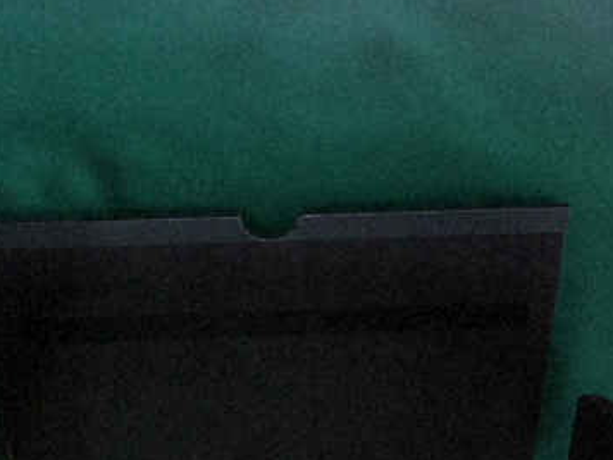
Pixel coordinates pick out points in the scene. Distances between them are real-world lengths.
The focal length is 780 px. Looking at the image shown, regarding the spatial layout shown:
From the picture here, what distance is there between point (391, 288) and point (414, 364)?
13 millimetres

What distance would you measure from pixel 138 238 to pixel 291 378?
1.20 inches

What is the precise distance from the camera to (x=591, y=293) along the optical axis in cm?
11.3

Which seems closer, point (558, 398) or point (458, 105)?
point (458, 105)

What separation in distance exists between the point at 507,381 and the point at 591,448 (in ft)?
0.047

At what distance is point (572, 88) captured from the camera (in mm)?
99

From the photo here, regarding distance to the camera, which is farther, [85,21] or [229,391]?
[229,391]

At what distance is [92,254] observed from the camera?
0.340 ft

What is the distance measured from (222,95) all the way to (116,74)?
0.013 m

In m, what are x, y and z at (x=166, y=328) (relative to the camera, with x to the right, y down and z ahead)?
(-0.019, 0.014, 0.109)

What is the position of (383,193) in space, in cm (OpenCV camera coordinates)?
(1.0, -0.5, 10.5)

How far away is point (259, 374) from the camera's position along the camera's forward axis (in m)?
0.114

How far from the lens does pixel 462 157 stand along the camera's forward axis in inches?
4.05

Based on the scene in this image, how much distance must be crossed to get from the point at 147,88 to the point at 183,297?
0.029m

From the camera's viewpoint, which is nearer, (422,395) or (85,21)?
(85,21)

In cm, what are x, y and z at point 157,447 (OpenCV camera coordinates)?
(-2.2, 3.2, 11.9)

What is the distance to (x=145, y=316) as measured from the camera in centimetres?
10.8

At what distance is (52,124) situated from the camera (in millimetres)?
99

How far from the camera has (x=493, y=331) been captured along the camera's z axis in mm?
112

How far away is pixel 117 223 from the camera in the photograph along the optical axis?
102mm
